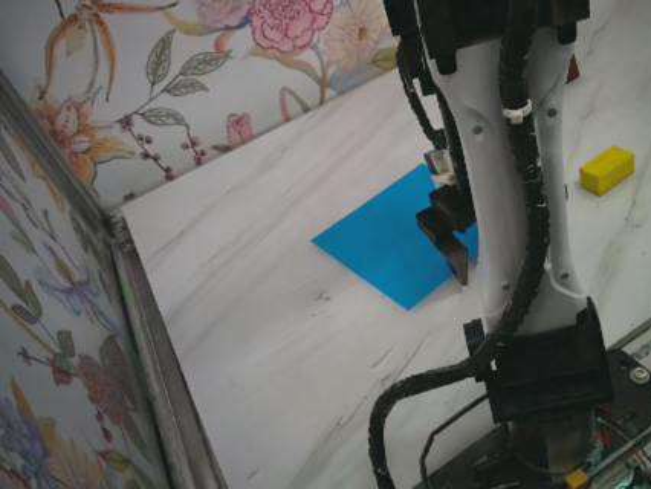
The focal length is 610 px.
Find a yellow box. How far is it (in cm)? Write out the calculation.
Position in the image: (621, 162)
Edges: (581, 187), (634, 153)
Span in the image = sqrt((634 - 581)^2 + (187 - 153)^2) = 63 px
Real span ≈ 6.9 cm
Distance = focal length * real span / span in the image = 610 * 6.9 / 63 = 66.8 cm
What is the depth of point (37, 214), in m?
0.771
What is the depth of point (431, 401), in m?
0.549
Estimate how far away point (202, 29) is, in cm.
96.6
